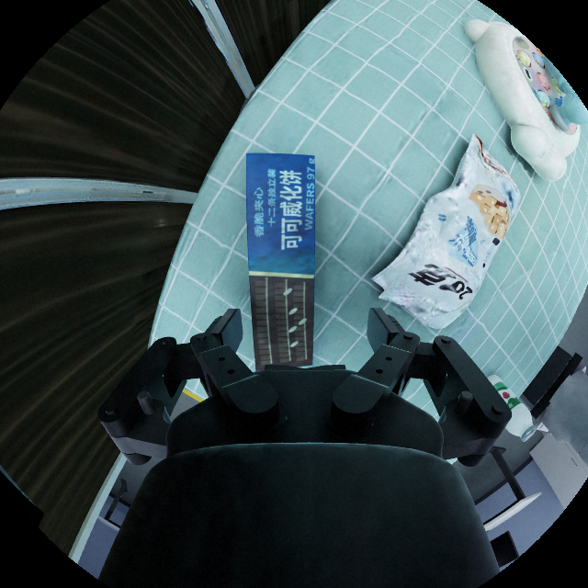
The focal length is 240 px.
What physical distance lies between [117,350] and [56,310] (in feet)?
0.56

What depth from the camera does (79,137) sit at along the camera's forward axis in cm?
21.0

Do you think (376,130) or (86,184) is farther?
(86,184)

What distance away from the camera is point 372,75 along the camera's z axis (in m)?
0.15

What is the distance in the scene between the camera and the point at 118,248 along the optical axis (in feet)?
1.31

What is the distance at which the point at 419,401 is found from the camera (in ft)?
0.86

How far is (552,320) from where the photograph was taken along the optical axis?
0.718 ft

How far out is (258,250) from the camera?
16.4cm

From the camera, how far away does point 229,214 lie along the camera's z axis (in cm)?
20.0

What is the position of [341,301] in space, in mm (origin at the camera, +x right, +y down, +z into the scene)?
(45, 7, 224)

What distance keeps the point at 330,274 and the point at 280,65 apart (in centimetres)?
21.0

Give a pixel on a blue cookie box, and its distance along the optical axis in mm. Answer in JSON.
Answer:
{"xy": [286, 241], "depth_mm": 164}

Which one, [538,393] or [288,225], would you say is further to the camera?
[538,393]

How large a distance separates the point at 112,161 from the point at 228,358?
1.600 feet

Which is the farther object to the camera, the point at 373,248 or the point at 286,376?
the point at 373,248

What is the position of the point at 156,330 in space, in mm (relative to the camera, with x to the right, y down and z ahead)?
(-158, 42, 241)

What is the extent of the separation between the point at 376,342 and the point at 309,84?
0.730 feet

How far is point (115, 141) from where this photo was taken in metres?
0.30
